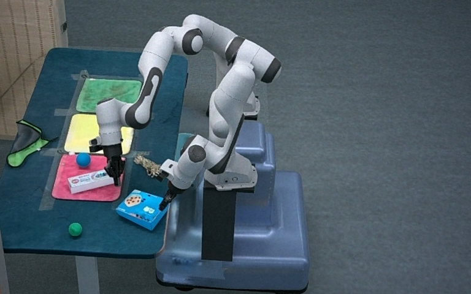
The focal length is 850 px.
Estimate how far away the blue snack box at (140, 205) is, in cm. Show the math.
Real size ≈ 16.3 cm
Endpoints: (125, 198), (161, 216)
Size in the image = sqrt((161 - 125)^2 + (216 - 198)^2) = 40 px
Distance = focal length * real size / size in the image = 850 * 16.3 / 40 = 346.4 cm
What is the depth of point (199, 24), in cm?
350.2
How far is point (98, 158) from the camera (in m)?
3.627
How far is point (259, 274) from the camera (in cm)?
385.5
